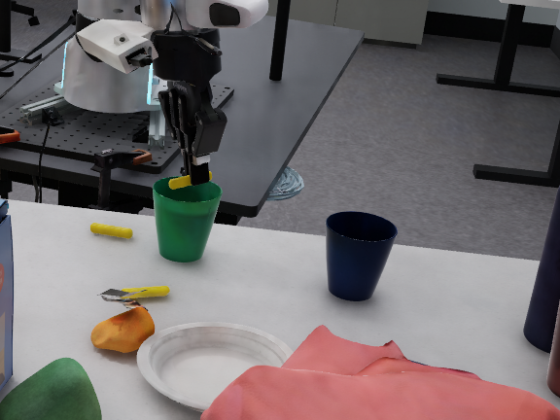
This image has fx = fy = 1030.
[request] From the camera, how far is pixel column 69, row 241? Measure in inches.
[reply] About 47.1 inches from the camera.
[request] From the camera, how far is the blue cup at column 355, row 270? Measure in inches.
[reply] About 43.9 inches from the camera.
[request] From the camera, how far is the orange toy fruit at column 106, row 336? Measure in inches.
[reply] About 38.4 inches from the camera.
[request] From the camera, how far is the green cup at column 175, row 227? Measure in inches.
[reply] About 45.3 inches from the camera.
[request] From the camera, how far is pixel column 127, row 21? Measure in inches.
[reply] About 42.6 inches from the camera.
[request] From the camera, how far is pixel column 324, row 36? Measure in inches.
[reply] About 96.8 inches from the camera.
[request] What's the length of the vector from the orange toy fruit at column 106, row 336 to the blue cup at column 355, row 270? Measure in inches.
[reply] 11.4 inches
